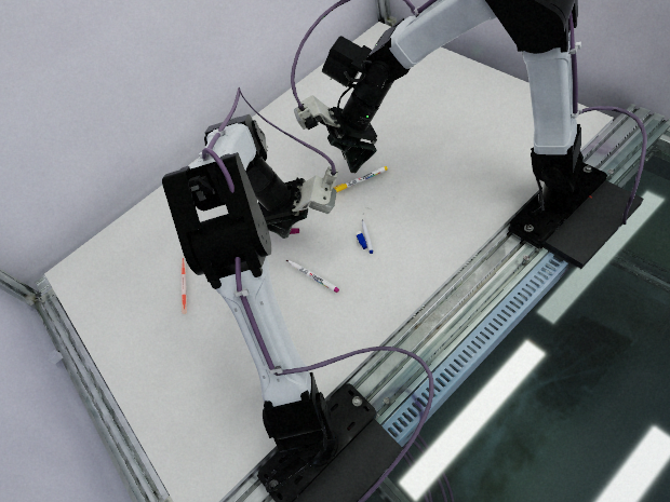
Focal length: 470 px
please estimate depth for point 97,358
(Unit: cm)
Close to 93.5 centimeters.
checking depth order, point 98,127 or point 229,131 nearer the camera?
Looks like point 229,131.
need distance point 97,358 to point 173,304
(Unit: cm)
Best guess: 17.5 centimeters.
